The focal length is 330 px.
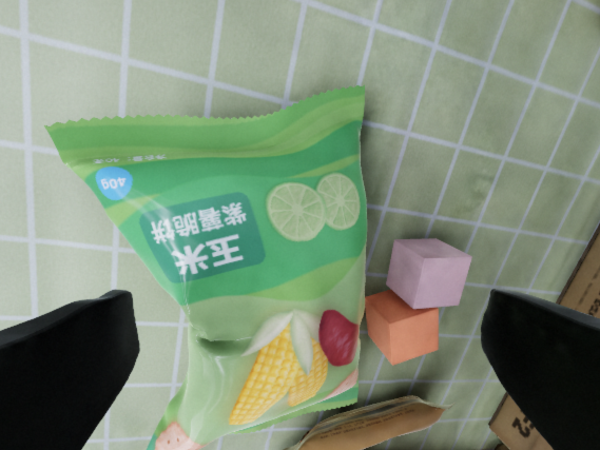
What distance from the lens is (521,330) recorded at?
8.0cm

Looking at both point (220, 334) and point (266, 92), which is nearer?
point (220, 334)

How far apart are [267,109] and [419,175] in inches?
4.19

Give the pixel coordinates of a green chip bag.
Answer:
(254, 288)

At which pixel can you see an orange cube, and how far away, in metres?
[392,327], 0.204 metres

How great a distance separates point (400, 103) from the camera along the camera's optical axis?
20.1 cm

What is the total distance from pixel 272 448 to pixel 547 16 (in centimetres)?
35.7

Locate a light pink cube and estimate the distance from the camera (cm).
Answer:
(436, 268), 20.0 cm

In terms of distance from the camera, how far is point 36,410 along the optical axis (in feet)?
0.186

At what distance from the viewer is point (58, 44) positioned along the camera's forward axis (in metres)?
0.150

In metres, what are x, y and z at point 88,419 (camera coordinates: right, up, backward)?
(-0.049, -0.045, -0.071)

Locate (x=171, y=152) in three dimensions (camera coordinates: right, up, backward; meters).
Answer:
(-0.053, 0.029, -0.135)

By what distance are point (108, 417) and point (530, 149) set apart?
1.126 feet

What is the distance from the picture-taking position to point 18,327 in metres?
0.062

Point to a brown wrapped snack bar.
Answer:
(347,431)

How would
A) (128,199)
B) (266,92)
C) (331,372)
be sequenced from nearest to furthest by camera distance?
(128,199), (331,372), (266,92)

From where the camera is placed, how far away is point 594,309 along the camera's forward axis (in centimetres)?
26.4

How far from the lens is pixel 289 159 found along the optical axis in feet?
0.484

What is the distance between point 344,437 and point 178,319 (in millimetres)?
143

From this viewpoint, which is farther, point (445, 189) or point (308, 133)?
point (445, 189)

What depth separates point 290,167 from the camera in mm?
144
